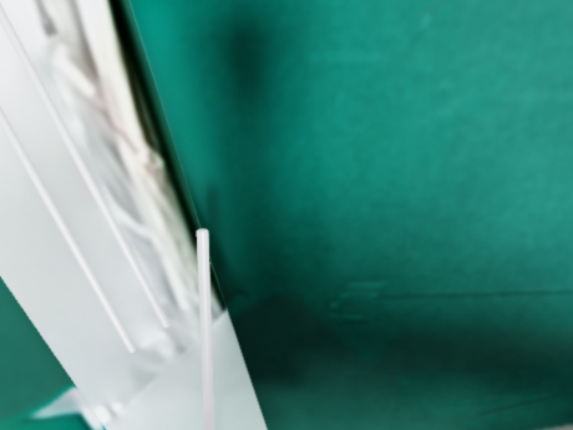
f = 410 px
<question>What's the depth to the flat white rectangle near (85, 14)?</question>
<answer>194 millimetres</answer>
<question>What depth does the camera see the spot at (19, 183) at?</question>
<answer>200 millimetres</answer>
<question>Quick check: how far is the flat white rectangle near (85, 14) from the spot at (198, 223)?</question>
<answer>117 millimetres</answer>
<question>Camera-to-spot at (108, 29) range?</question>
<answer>196 millimetres</answer>
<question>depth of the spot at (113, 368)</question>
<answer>220 millimetres</answer>
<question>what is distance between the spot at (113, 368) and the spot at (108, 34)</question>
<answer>183 millimetres</answer>
